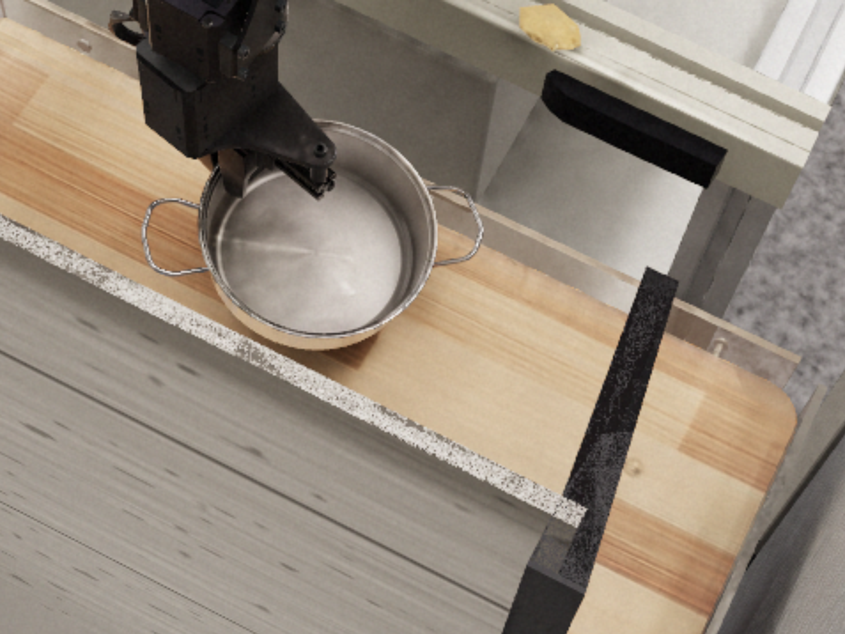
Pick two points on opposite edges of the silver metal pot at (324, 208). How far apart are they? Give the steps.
True size ≈ 9.8 cm
Opposite edges: (252, 329), (371, 133)
Size in the image = √((371 − 252)² + (329 − 133)²) = 229 px
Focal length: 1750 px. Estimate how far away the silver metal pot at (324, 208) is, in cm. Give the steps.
Depth = focal length × true size ÷ size in the image = 1750 × 9.8 ÷ 229 = 74.9 cm
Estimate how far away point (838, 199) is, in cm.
144.7
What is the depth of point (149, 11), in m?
0.60
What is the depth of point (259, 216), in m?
0.74
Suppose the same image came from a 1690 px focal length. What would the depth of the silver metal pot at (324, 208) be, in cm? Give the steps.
Depth = focal length × true size ÷ size in the image = 1690 × 9.8 ÷ 229 = 72.3 cm
